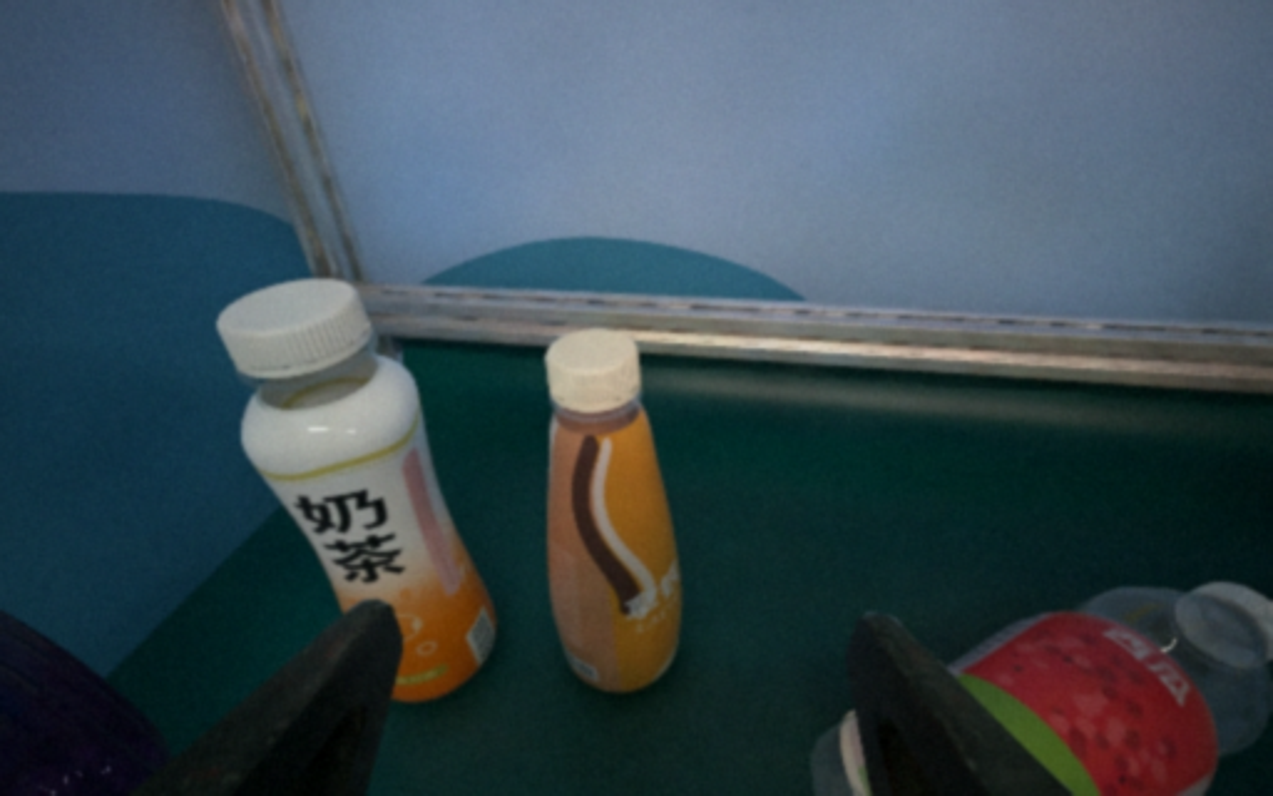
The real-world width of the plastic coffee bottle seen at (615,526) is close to 1.9 in.
